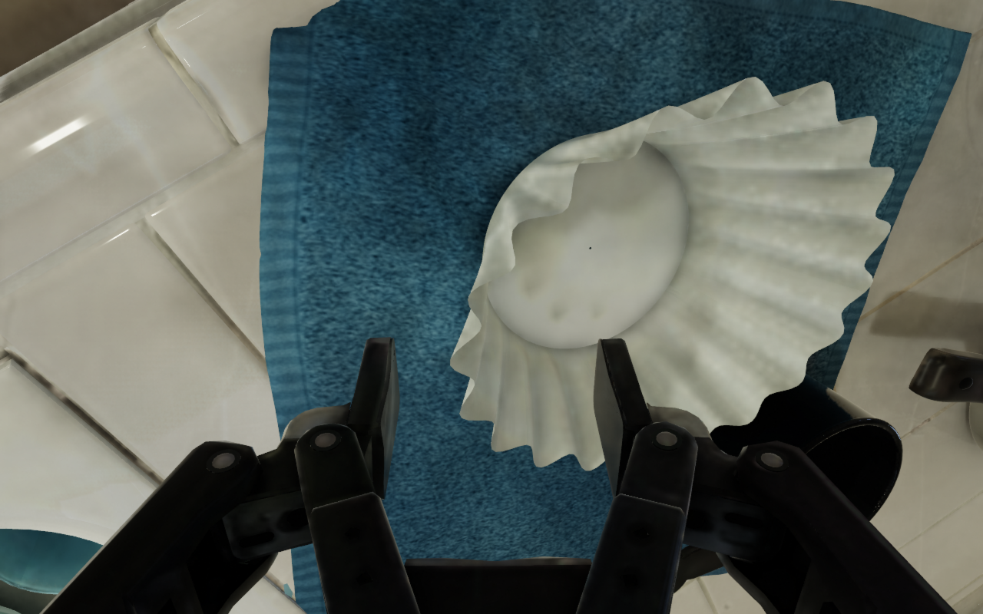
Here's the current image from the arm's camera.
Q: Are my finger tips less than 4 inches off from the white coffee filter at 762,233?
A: No
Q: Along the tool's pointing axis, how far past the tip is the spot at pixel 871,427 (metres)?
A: About 0.088 metres
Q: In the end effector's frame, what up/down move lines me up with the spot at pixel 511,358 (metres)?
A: Down 0.040 metres
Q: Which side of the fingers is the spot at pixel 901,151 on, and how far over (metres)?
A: Right 0.183 metres
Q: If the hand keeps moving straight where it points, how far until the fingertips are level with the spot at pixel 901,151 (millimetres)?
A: About 148 millimetres
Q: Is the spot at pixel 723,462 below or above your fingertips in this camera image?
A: Below
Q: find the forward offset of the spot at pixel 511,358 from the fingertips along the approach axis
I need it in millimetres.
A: About 65 millimetres
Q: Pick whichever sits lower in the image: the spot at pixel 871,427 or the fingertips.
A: The spot at pixel 871,427
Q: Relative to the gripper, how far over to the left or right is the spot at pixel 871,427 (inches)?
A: Right 6.6 inches
